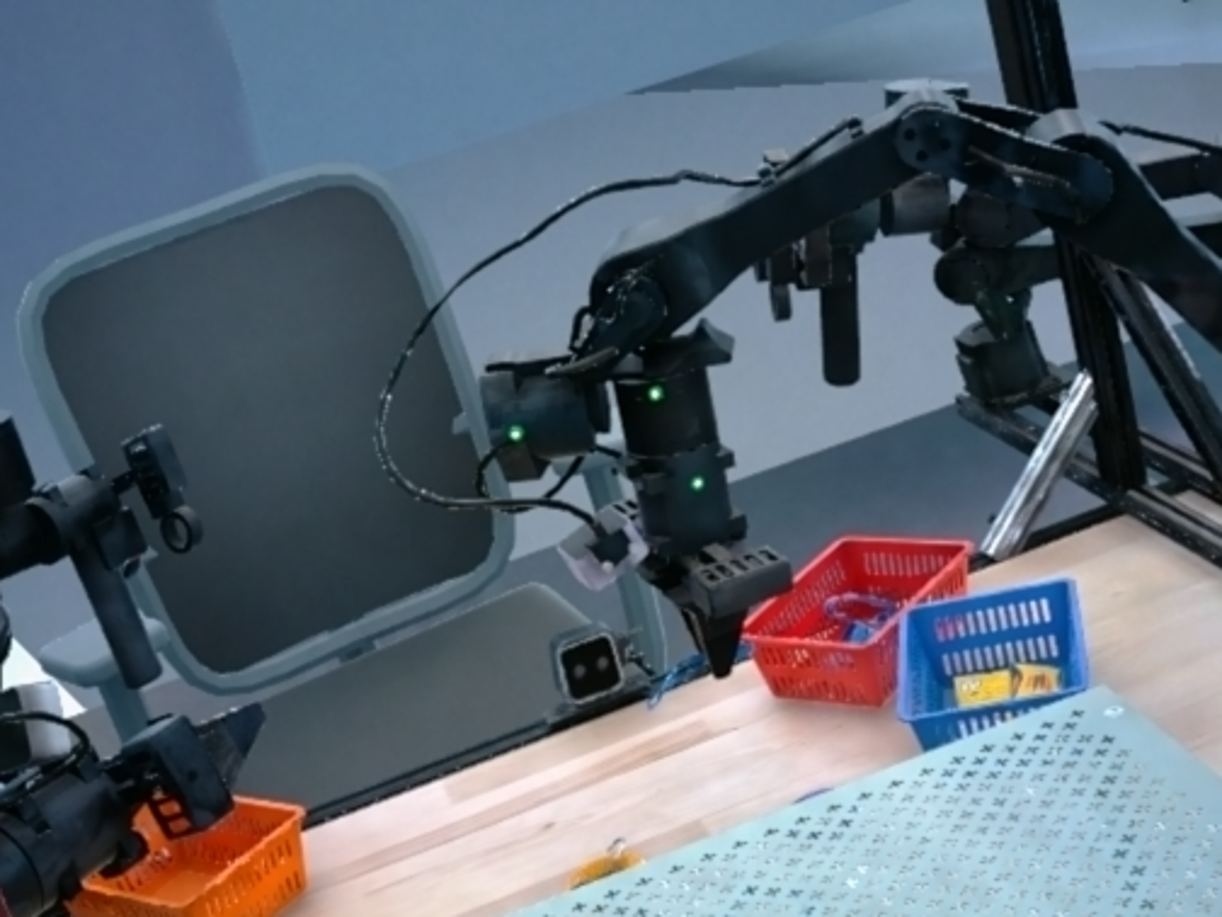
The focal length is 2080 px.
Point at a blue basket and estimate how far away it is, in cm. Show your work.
Location: (924, 663)
Opposite edges: (897, 683), (1086, 648)
Apparent size = sqrt((1086 - 897)^2 + (683 - 648)^2) = 192 px
Real size: about 11.6 cm
Distance from the camera = focal length * real size / apparent size = 2080 * 11.6 / 192 = 125.7 cm
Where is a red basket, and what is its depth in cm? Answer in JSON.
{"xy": [866, 673], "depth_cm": 136.2}
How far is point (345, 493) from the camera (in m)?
2.52
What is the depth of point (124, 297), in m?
2.43
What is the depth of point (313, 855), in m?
1.40
